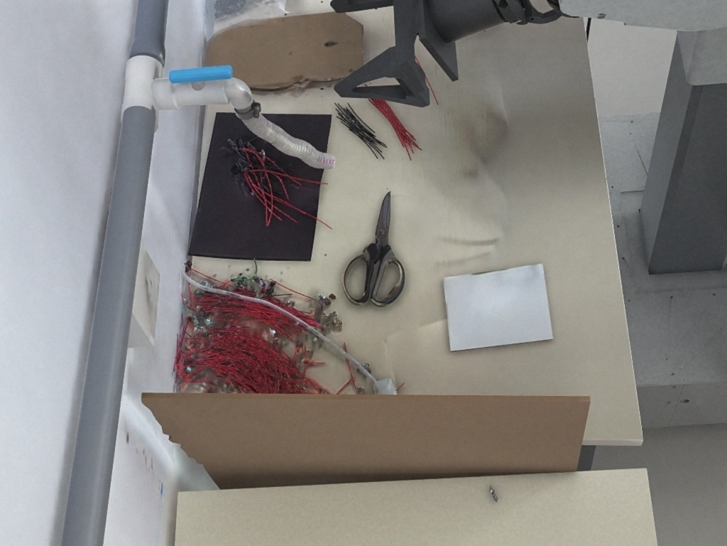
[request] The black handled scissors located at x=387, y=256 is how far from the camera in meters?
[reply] The black handled scissors located at x=387, y=256 sits about 1.29 m away.
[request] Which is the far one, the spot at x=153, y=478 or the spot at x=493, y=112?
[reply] The spot at x=493, y=112, I'd say.
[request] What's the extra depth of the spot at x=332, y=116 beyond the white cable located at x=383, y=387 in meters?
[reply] It's 0.19 m deeper.
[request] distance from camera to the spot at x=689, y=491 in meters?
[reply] 1.88 m.
